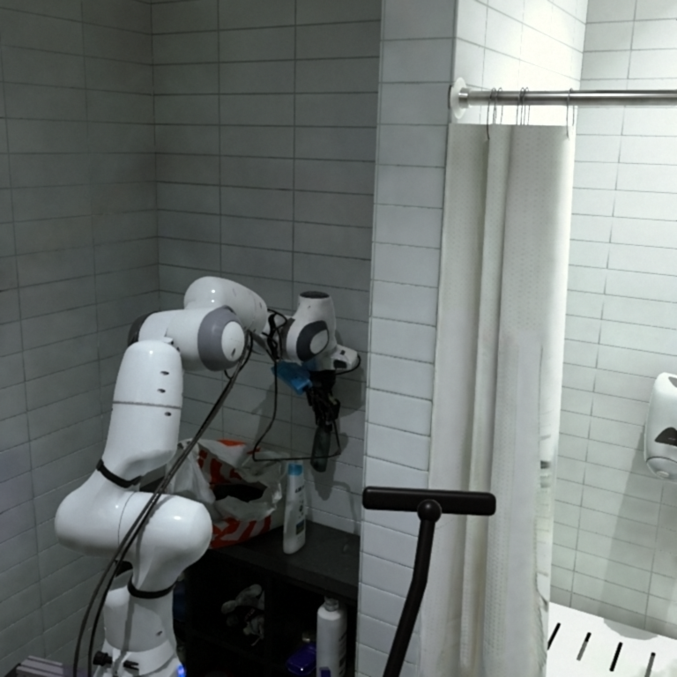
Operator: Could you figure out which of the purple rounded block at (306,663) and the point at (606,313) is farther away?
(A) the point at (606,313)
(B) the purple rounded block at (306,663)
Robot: A
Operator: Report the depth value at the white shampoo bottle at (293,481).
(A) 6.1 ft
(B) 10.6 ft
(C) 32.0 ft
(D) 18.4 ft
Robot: A
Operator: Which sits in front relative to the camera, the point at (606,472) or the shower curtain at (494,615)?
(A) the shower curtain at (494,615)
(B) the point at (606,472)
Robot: A
